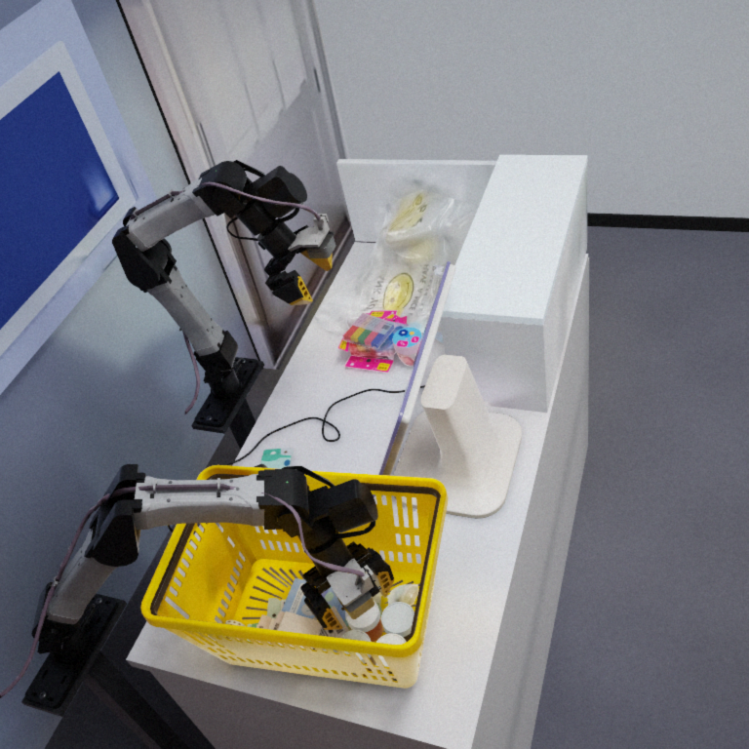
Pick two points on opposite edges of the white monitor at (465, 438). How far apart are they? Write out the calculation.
True size ~ 22.3 cm
Edge pixels: (414, 420), (516, 457)
Size in the image = sqrt((516 - 414)**2 + (457 - 420)**2) = 109 px
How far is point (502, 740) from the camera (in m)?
1.440
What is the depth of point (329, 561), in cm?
120.8
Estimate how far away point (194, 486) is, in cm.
112.0
